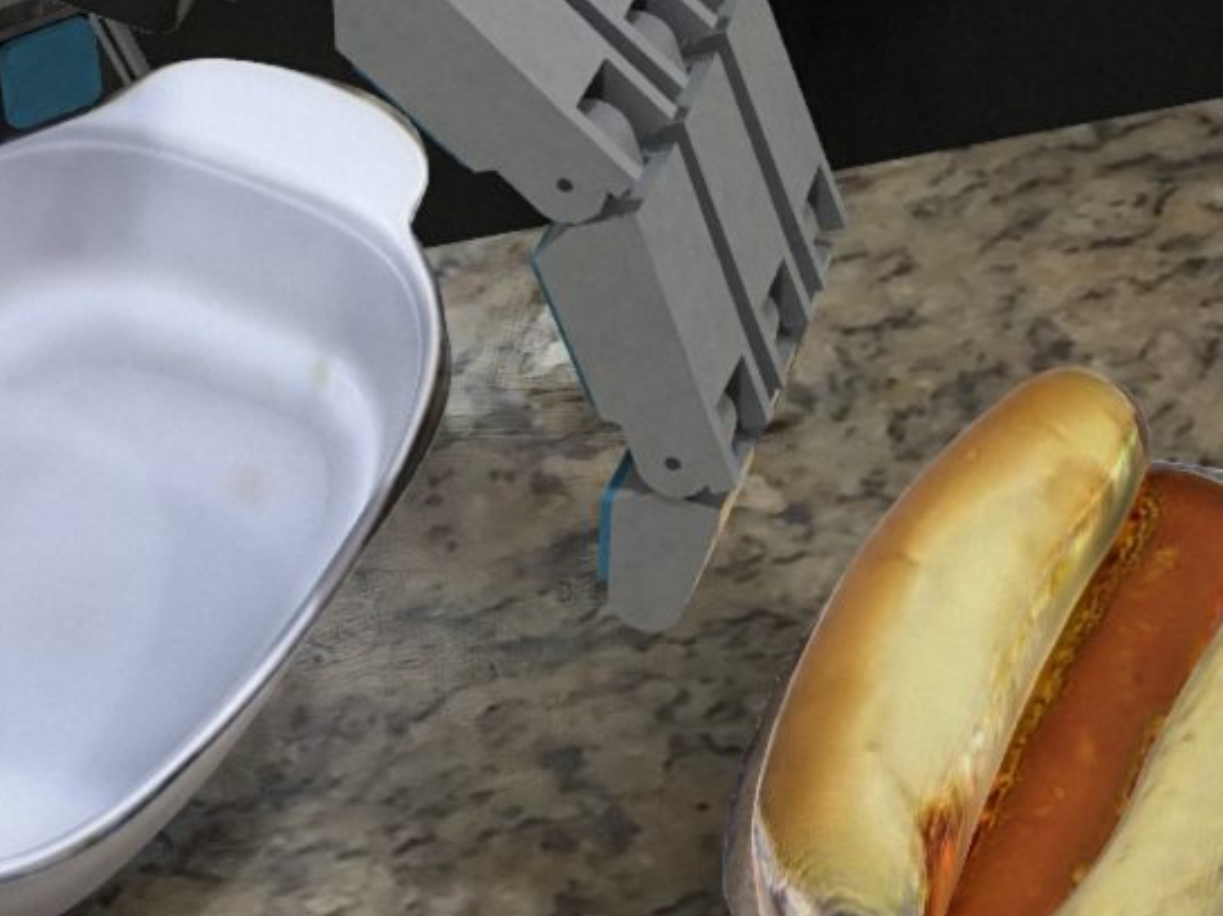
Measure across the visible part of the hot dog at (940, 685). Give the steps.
Actual span ≈ 4.5 cm
Opposite edges: (819, 611), (1014, 730)
Span in the image = √((1014 - 819)² + (730 - 611)²) = 228 px
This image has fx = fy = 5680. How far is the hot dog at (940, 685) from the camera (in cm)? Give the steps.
Distance = focal length × actual span / span in the image = 5680 × 4.5 / 228 = 112.1 cm
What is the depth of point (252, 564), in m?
1.201
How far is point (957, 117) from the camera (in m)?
1.990
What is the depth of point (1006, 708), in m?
1.098
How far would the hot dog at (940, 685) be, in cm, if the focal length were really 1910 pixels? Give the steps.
Distance = focal length × actual span / span in the image = 1910 × 4.5 / 228 = 37.7 cm
